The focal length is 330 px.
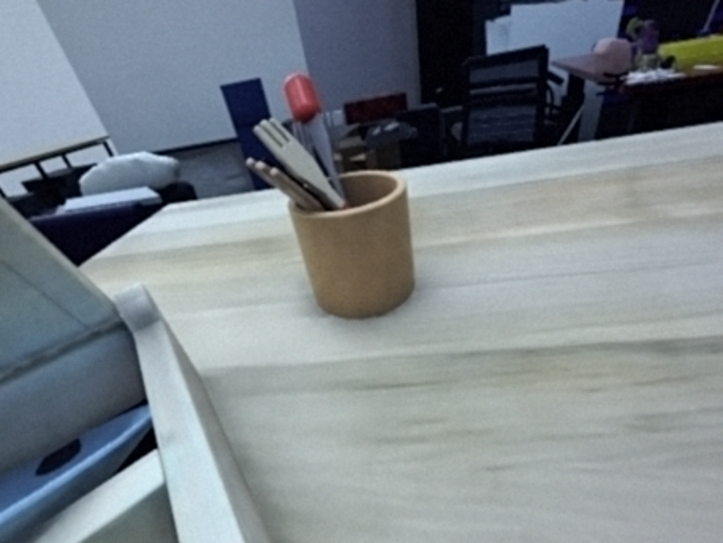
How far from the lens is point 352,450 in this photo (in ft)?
0.360

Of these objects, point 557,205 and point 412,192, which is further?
point 412,192

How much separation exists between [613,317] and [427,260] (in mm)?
92

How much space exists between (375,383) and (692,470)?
93 millimetres

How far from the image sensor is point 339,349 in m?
0.149

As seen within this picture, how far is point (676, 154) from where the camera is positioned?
273 mm

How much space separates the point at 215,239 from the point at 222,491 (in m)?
0.248

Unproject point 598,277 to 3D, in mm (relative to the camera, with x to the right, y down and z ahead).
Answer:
(115, 2, 161)

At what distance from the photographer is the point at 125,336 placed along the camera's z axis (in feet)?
0.373

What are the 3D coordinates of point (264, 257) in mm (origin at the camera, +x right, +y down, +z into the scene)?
(-71, -11, 236)

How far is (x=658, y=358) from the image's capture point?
121mm

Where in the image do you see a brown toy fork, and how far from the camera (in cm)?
(277, 176), 11.6 cm

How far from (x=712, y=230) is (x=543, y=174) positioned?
12.4 cm

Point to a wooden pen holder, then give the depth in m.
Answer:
(339, 262), 0.144 m

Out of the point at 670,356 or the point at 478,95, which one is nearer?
the point at 670,356

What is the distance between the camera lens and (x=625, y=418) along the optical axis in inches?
4.14

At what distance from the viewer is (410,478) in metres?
0.100

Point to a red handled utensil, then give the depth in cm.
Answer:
(306, 105), 17.2 cm

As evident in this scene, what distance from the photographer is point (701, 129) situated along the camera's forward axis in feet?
1.029

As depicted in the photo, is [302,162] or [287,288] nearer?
[302,162]
